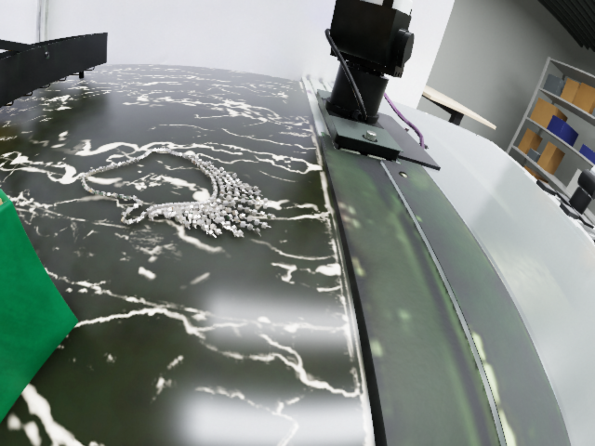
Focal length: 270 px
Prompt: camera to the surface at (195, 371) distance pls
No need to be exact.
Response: Roughly 3 inches from the viewpoint.

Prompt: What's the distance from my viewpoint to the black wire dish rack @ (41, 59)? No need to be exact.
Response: Around 8 inches.

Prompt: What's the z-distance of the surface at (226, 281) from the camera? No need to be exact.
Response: Estimated at 5 inches.

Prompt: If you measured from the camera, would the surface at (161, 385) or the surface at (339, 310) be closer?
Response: The surface at (161, 385) is in front.

